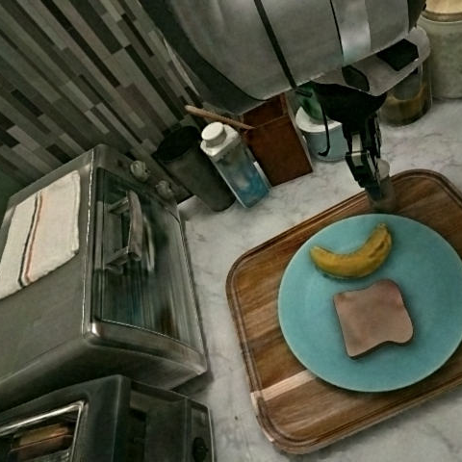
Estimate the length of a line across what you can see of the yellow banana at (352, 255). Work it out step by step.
Actual size ≈ 10.7 cm
Endpoints: (318, 267), (390, 243)
Size in pixels = √((390 − 318)² + (267 − 243)²) = 76 px
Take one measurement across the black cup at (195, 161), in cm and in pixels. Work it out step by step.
Actual size ≈ 17.6 cm
Endpoints: (168, 134), (234, 201)
Size in pixels = √((234 − 168)² + (201 − 134)²) = 94 px
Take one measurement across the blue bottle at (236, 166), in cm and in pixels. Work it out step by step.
Actual size ≈ 6.3 cm
Endpoints: (222, 177), (250, 157)
Size in pixels = √((250 − 222)² + (177 − 157)²) = 34 px
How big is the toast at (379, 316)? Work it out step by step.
Actual size ≈ 8.7 cm
Endpoints: (340, 327), (407, 309)
Size in pixels = √((407 − 340)² + (327 − 309)²) = 69 px
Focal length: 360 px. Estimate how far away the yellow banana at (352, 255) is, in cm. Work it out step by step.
Depth = focal length × actual size ÷ size in pixels = 360 × 10.7 ÷ 76 = 50.7 cm
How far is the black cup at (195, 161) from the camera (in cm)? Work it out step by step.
Depth = focal length × actual size ÷ size in pixels = 360 × 17.6 ÷ 94 = 67.4 cm
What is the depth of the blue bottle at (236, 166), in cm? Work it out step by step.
Depth = focal length × actual size ÷ size in pixels = 360 × 6.3 ÷ 34 = 66.7 cm
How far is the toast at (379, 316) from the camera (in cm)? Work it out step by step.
Depth = focal length × actual size ÷ size in pixels = 360 × 8.7 ÷ 69 = 45.4 cm
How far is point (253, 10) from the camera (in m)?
0.215
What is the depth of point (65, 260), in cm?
46.1
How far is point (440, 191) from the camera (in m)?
0.550
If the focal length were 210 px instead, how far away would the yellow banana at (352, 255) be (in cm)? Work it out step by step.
Depth = focal length × actual size ÷ size in pixels = 210 × 10.7 ÷ 76 = 29.6 cm
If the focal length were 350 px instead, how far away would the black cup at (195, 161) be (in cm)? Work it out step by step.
Depth = focal length × actual size ÷ size in pixels = 350 × 17.6 ÷ 94 = 65.5 cm
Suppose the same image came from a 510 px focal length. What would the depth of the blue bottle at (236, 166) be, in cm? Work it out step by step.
Depth = focal length × actual size ÷ size in pixels = 510 × 6.3 ÷ 34 = 94.5 cm
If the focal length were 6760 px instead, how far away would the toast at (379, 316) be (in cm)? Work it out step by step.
Depth = focal length × actual size ÷ size in pixels = 6760 × 8.7 ÷ 69 = 852.3 cm
